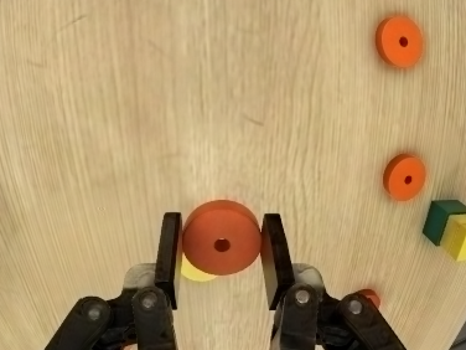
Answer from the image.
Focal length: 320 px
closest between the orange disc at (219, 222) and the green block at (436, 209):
the orange disc
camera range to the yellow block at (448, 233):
20cm
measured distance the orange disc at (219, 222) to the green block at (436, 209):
20cm
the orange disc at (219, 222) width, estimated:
3cm
